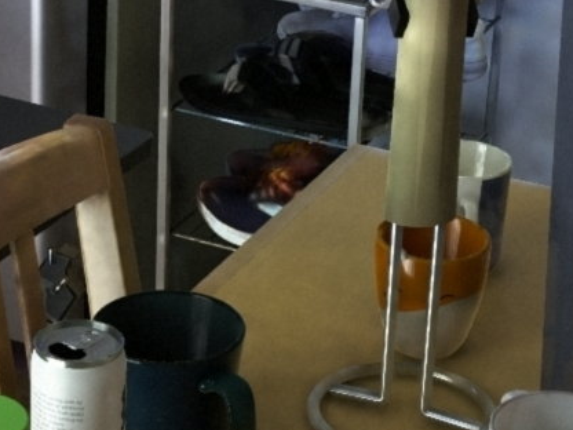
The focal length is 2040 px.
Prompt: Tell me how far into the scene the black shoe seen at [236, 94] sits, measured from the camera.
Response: Approximately 9.5 feet

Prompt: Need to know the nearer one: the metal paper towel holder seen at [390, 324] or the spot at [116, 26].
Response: The metal paper towel holder seen at [390, 324]

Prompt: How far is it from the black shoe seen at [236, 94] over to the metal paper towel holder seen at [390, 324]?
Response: Approximately 4.9 feet

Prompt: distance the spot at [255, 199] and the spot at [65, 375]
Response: Approximately 5.6 feet

